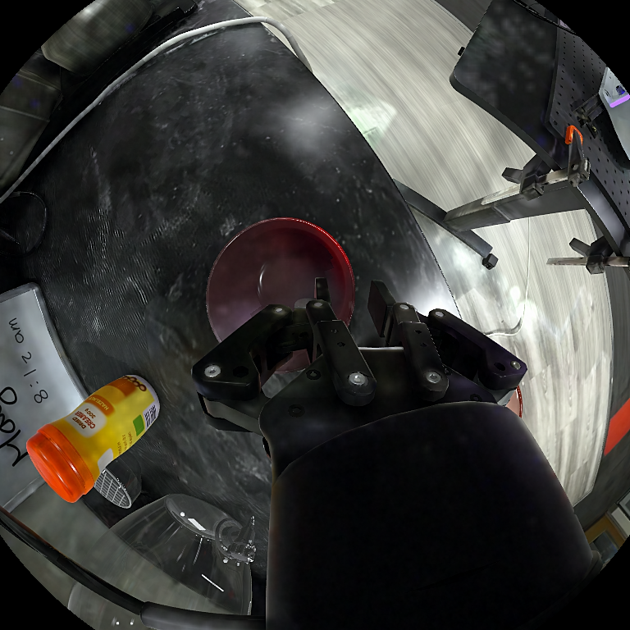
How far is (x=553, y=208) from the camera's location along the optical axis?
1.189ft

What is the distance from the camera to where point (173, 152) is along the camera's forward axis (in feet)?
0.702

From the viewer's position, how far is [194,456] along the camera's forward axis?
0.296m

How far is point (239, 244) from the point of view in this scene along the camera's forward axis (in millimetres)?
196

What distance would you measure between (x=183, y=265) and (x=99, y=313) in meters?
0.156

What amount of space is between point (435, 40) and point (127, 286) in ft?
5.665

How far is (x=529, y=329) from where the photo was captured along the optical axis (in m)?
1.044

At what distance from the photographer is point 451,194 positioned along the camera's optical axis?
0.955 m

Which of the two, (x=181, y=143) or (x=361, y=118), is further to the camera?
(x=361, y=118)

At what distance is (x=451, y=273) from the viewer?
1.031 metres

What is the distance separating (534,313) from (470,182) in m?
0.728

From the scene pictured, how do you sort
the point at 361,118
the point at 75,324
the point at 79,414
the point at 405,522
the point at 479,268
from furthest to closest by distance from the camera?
1. the point at 479,268
2. the point at 361,118
3. the point at 75,324
4. the point at 79,414
5. the point at 405,522

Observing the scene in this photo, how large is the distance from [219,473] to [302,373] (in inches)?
12.32

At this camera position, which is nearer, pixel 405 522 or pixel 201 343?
pixel 405 522

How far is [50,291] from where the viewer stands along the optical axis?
0.267 m

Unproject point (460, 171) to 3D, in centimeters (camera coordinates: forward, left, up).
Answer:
(92.6, -64.2, 63.1)

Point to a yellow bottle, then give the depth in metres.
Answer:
[130,398], 0.230 metres

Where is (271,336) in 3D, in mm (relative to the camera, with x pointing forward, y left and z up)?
(124, 20, -10)
